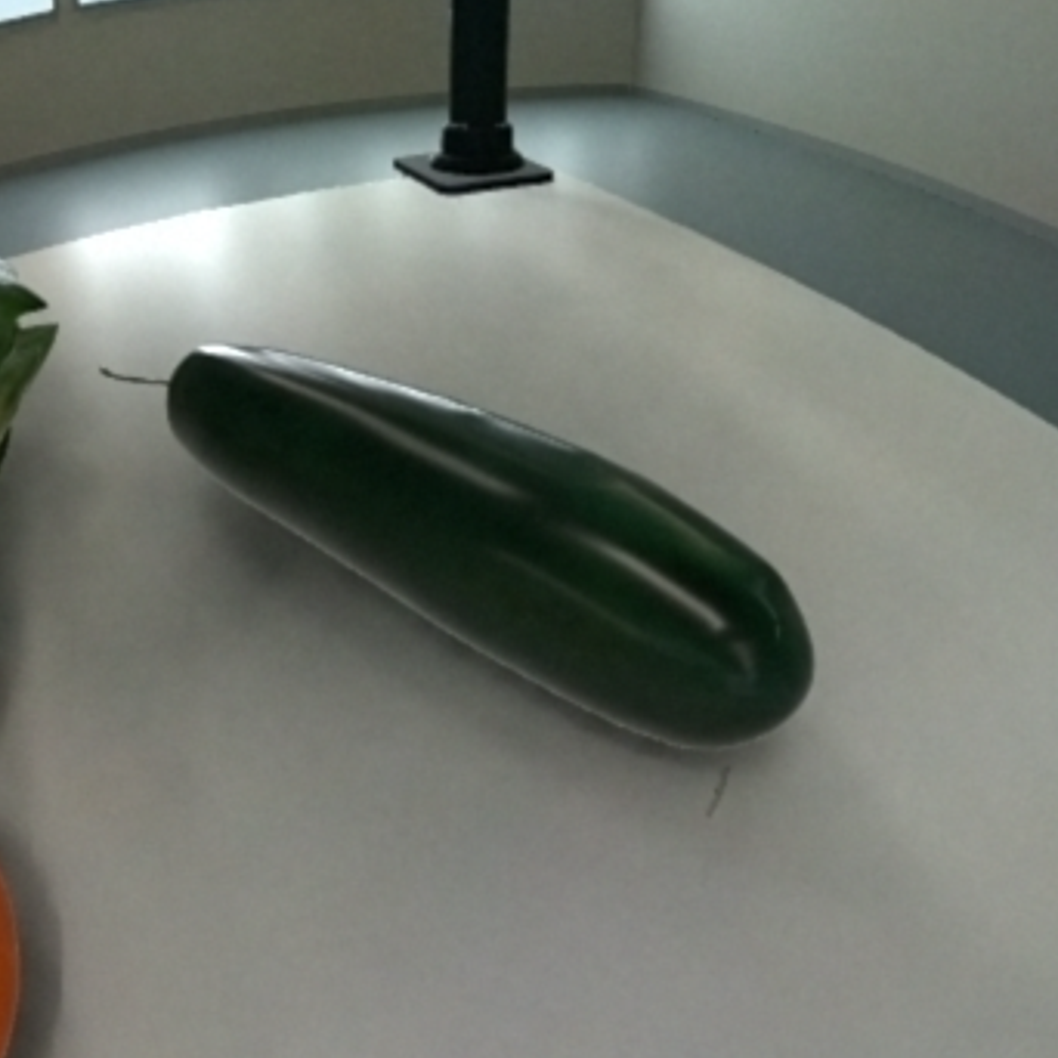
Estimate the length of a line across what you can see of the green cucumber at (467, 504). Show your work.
Actual size ≈ 4.0 cm
Endpoints: (411, 607), (514, 421)
Apparent size = √((514 − 411)² + (607 − 421)²) = 213 px
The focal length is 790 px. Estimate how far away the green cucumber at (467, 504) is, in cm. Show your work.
Depth = focal length × actual size ÷ apparent size = 790 × 4.0 ÷ 213 = 14.8 cm
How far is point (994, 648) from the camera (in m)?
0.156
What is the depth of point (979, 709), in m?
0.142
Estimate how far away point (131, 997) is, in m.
0.088
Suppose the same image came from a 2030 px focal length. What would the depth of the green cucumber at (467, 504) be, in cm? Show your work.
Depth = focal length × actual size ÷ apparent size = 2030 × 4.0 ÷ 213 = 38.1 cm
